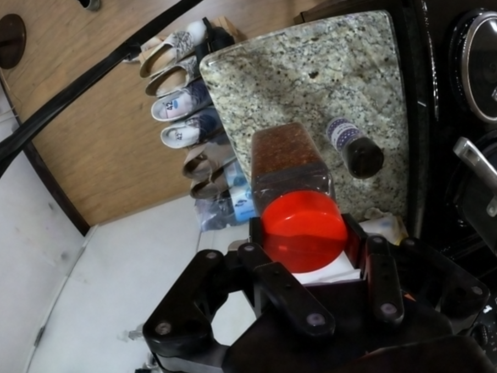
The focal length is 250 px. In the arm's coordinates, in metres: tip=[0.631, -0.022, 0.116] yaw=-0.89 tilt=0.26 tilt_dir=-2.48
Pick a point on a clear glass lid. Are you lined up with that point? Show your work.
Clear glass lid: pixel (487, 86)
Where the gripper would land: (294, 204)
Gap right in the picture ≈ 0.298 m
Gap up in the picture ≈ 0.111 m
Picture right, in the arm's axes = (cos(yaw), sin(yaw)) = (cos(-0.89), sin(-0.89)) = (0.629, -0.777)
Picture up, in the arm's axes = (-sin(yaw), cos(yaw)) = (0.777, 0.629)
Move = gap right × picture right + gap up × picture up = 0.298 × (0.629, -0.777) + 0.111 × (0.777, 0.629) = (0.274, -0.162) m
Goal = tip + move = (0.631, -0.022) + (0.274, -0.162) = (0.905, -0.184) m
Distance to move = √(0.274² + (-0.162)²) = 0.318 m
Lined up (within 0.02 m)? 0.318 ≥ 0.02, so no
